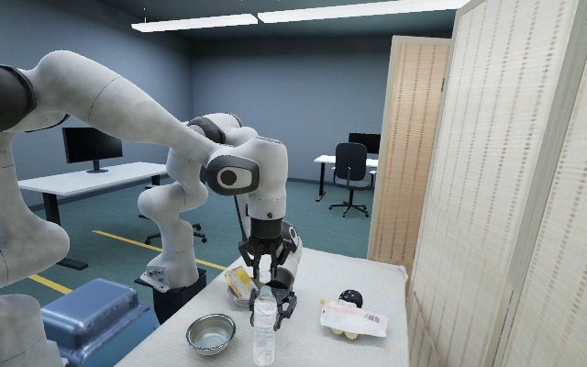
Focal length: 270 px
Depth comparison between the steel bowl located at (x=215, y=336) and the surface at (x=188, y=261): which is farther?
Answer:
surface at (x=188, y=261)
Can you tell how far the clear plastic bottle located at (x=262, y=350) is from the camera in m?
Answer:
0.694
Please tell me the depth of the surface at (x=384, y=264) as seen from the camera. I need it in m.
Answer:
1.259
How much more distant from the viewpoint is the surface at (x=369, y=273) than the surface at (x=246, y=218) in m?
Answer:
0.293
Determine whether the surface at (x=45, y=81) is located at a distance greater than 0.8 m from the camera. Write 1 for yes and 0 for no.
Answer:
0
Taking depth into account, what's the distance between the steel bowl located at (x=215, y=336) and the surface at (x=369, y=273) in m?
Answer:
0.677
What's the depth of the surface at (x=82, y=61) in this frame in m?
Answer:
0.467
